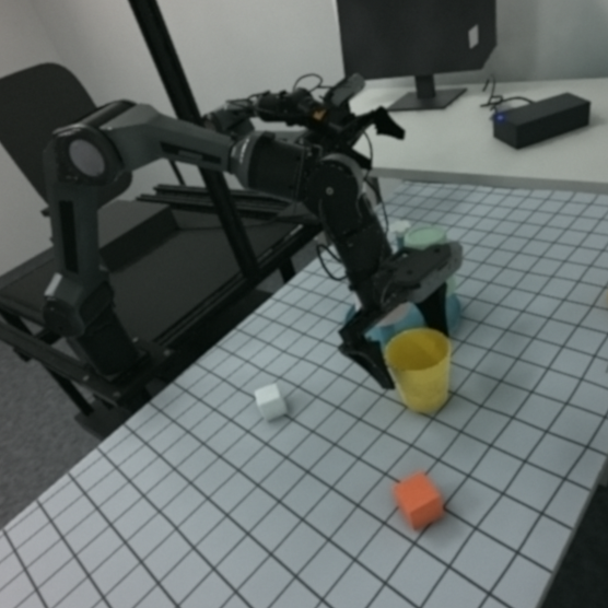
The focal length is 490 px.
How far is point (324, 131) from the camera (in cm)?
96.7
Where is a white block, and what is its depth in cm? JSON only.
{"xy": [271, 409], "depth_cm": 64.8}
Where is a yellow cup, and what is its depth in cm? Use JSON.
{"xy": [424, 386], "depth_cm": 56.5}
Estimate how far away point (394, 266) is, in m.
0.490
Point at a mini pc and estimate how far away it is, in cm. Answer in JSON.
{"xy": [562, 106], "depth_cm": 114.0}
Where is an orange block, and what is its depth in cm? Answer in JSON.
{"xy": [417, 488], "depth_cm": 48.8}
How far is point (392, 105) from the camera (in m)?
1.625
